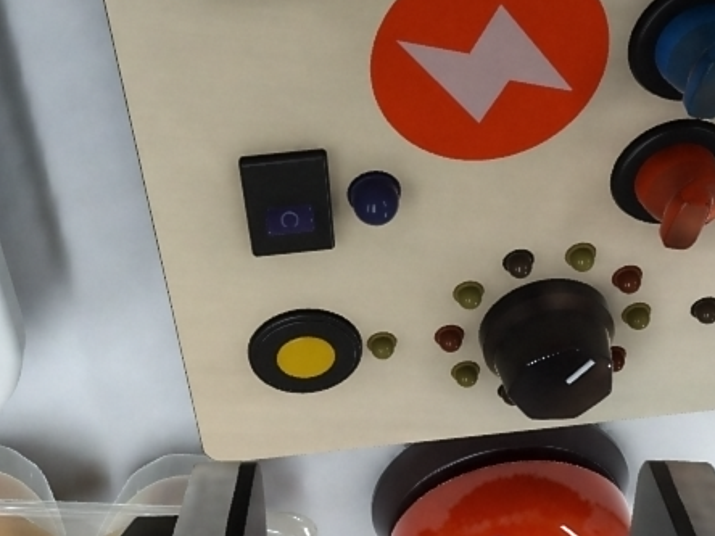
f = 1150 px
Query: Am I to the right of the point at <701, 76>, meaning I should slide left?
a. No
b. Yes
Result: a. No
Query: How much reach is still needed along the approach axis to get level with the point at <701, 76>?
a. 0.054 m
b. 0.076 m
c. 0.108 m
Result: b. 0.076 m
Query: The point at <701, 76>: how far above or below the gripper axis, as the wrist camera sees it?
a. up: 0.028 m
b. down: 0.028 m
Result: a. up: 0.028 m
